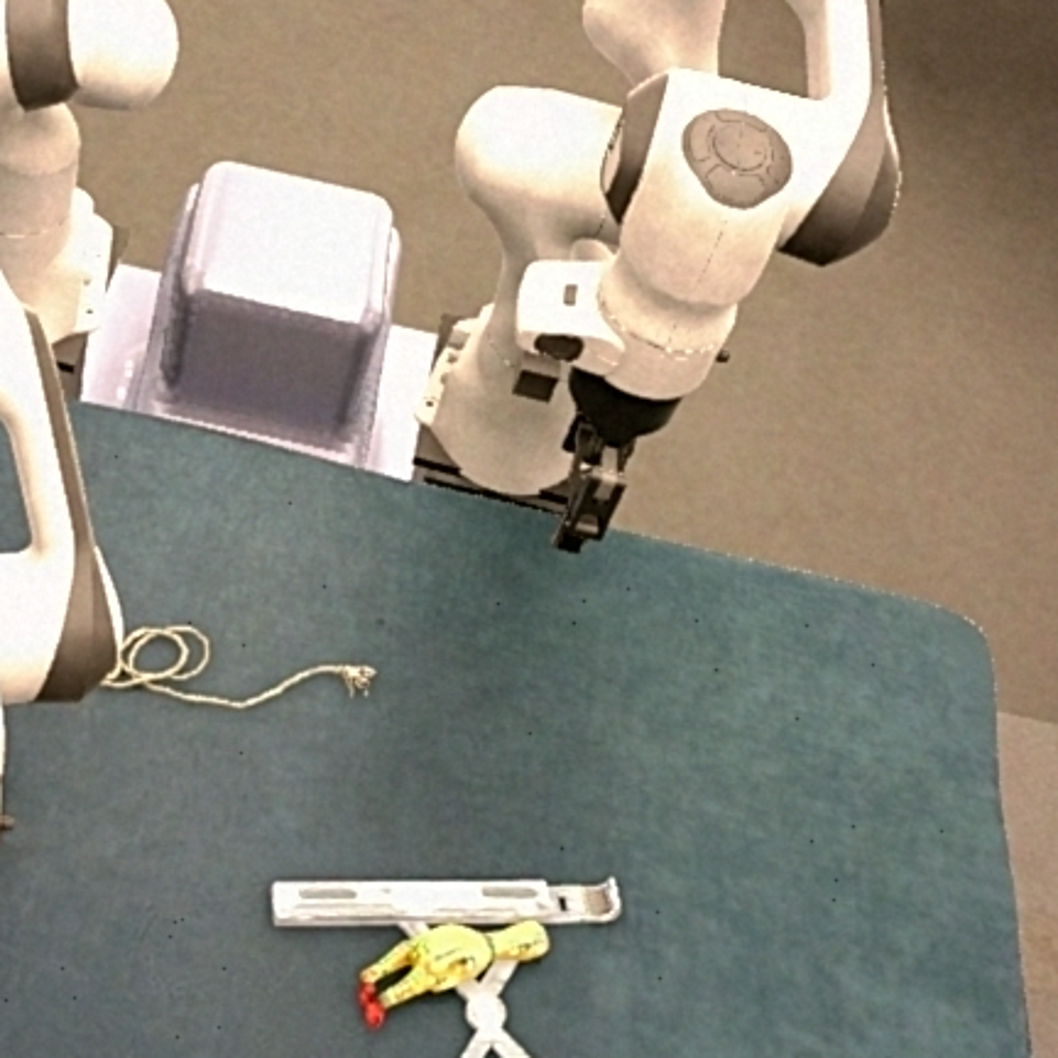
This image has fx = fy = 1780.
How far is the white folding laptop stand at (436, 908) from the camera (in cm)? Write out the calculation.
True size ≈ 27.6 cm
Endpoints: (272, 910), (619, 907)
Size in pixels = √((619 − 272)² + (910 − 907)²) = 347 px
Distance = focal length × true size / size in pixels = 1780 × 27.6 / 347 = 141.6 cm
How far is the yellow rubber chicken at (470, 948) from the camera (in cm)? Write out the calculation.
True size ≈ 14.7 cm
Endpoints: (360, 998), (533, 920)
Size in pixels = √((533 − 360)² + (998 − 920)²) = 190 px
Distance = focal length × true size / size in pixels = 1780 × 14.7 / 190 = 137.7 cm
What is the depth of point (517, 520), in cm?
165.4
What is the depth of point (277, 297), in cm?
176.4
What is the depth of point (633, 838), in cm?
144.6
